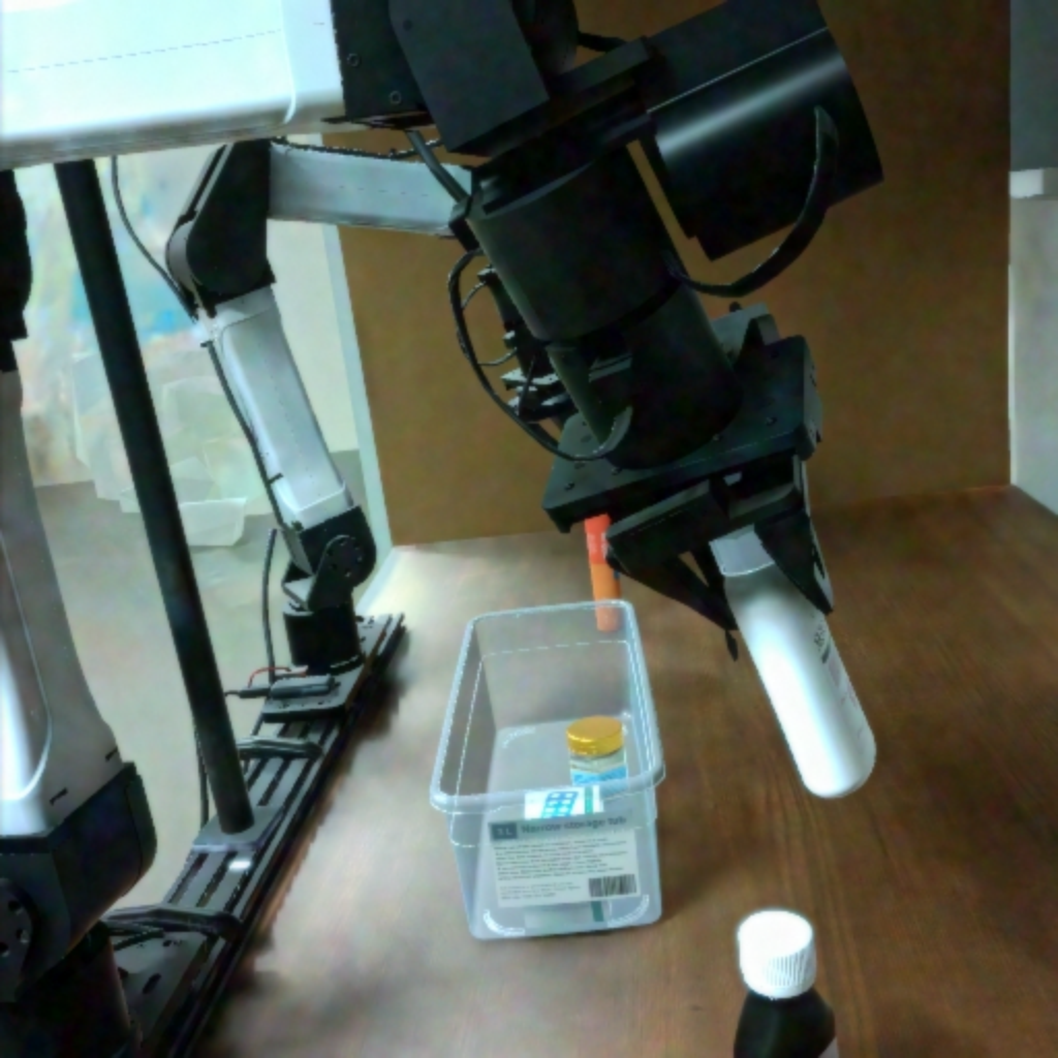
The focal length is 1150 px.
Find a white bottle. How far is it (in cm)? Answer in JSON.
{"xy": [765, 623], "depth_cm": 44.7}
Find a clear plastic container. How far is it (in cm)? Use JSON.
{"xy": [544, 672], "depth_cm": 94.1}
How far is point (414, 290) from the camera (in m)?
1.469
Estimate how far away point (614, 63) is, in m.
0.347
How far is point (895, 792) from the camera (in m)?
0.778
